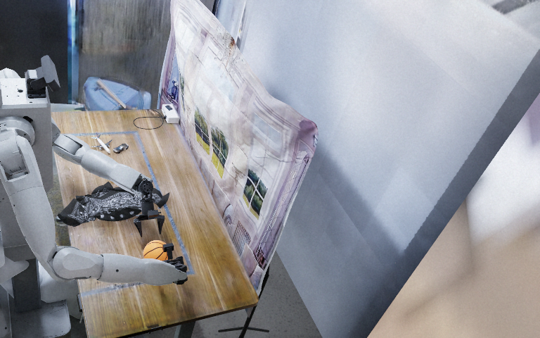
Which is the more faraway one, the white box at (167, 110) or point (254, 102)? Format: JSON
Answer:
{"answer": "white box at (167, 110)"}
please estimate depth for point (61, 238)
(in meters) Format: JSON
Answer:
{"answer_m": 3.28}
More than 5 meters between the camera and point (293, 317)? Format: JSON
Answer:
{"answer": false}
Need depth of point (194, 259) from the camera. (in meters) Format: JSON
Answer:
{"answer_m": 2.34}
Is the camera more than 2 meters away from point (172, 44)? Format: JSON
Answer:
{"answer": true}
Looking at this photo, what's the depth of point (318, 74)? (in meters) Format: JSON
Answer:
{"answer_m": 2.97}
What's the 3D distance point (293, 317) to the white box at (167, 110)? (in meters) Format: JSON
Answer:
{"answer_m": 1.56}
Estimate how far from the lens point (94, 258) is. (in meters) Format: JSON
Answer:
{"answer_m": 1.77}
